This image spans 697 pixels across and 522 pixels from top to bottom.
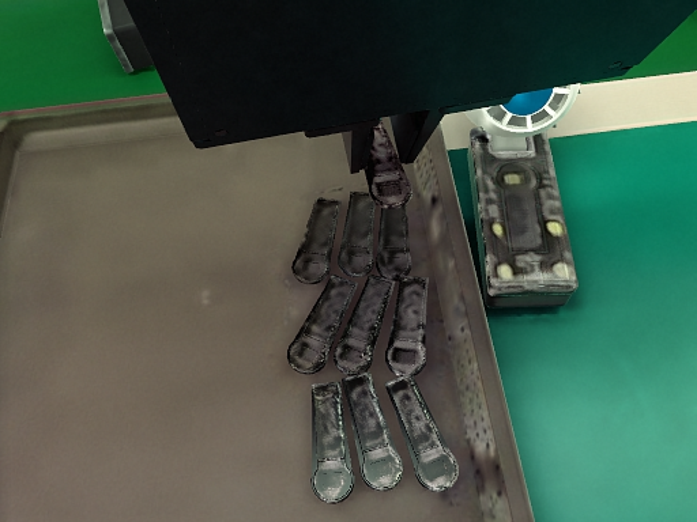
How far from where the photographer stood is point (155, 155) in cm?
39.1

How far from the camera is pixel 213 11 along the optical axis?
131 millimetres

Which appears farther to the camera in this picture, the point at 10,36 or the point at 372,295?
the point at 10,36

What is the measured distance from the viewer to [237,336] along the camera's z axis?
0.326 metres

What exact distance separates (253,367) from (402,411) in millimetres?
78

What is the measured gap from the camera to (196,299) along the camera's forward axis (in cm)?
33.8

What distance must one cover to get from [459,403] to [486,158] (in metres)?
0.139

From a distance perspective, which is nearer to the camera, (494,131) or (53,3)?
(494,131)

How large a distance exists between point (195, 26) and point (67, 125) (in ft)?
0.968

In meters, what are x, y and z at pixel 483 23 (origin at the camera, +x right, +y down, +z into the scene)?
(0.035, -0.061, 0.161)

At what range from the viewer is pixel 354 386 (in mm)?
306

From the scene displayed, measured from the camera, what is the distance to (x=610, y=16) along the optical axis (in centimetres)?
17.2

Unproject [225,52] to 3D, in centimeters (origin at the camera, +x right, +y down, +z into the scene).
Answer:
(-2.9, -5.0, 14.8)

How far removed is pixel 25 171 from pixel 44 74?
0.355 feet

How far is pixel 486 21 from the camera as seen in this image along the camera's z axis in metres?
0.159

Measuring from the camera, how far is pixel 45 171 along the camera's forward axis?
1.278 ft

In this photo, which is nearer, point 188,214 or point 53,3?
point 188,214
